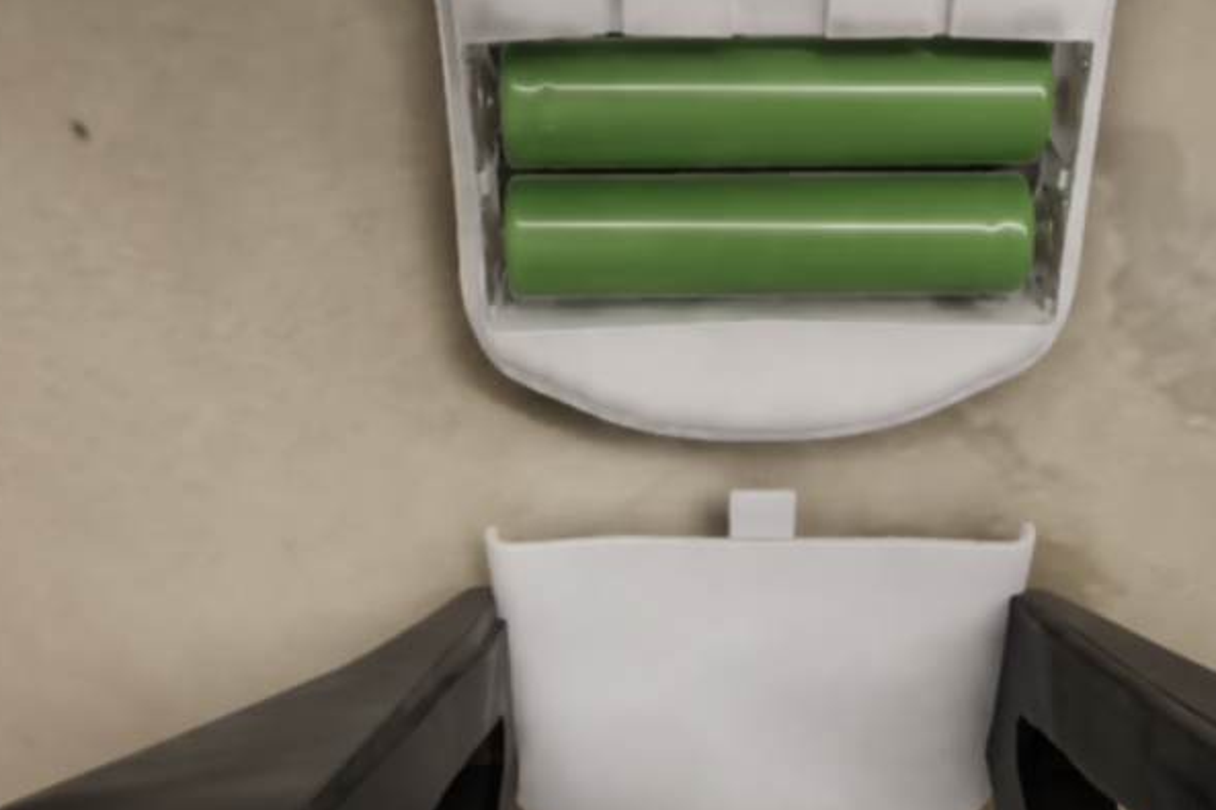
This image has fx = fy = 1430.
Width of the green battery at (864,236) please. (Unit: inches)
~0.4 in.
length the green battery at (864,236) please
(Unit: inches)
~1.7 in.
